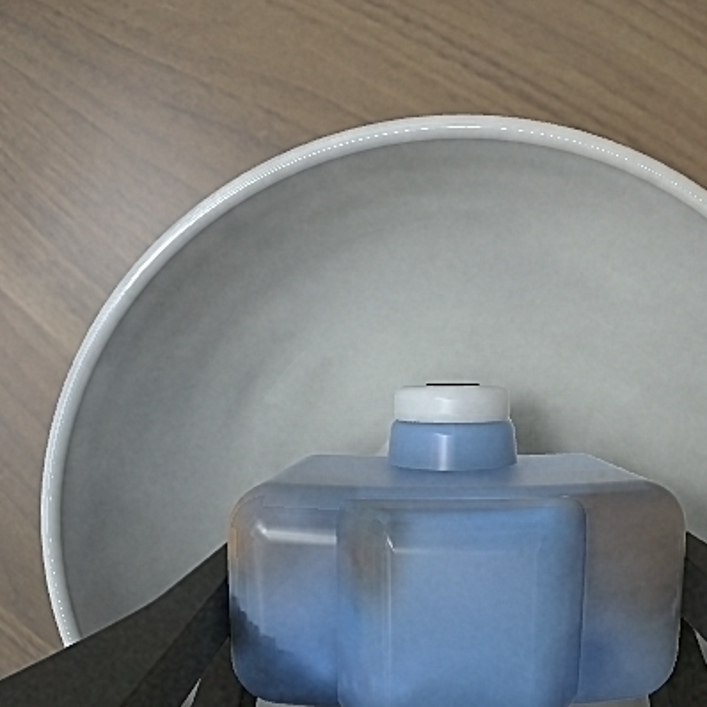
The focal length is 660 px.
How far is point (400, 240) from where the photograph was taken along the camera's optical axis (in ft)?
0.426

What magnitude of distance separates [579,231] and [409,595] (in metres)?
0.077

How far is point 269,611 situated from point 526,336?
0.279 ft

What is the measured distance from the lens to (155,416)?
0.126 m

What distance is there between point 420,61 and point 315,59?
29 mm

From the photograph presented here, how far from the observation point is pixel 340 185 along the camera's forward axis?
0.366 feet

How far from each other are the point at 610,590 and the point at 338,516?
38 mm

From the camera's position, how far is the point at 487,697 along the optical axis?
0.074 m

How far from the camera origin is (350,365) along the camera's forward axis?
148 millimetres

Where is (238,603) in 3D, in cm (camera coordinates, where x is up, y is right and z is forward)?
(-3.5, -1.6, 8.7)

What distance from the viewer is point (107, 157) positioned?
174 millimetres

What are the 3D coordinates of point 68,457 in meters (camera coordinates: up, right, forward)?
(-0.019, -0.049, 0.107)

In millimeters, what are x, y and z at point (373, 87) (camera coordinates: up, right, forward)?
(70, 5, 166)

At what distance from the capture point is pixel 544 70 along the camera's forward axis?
0.161 m

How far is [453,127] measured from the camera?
99 millimetres

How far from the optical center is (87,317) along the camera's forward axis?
17.3 cm

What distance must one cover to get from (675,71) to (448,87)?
2.57 inches
